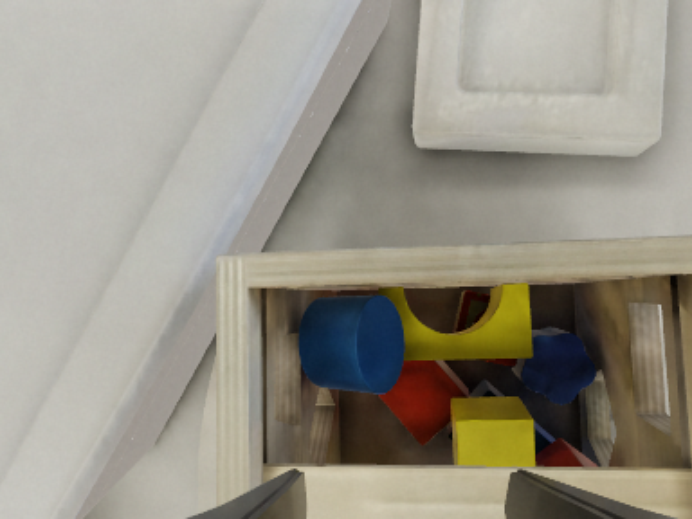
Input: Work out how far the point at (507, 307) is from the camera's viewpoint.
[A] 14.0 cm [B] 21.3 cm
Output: B
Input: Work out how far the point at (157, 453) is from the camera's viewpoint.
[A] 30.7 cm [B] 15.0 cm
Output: A
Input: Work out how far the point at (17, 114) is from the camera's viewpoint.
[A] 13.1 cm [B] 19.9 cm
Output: B
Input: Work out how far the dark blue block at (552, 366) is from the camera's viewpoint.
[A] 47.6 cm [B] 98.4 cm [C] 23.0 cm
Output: C
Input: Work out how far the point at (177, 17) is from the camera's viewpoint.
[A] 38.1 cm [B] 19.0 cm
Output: B
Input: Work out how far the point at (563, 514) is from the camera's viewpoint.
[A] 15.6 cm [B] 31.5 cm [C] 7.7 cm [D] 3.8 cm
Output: C
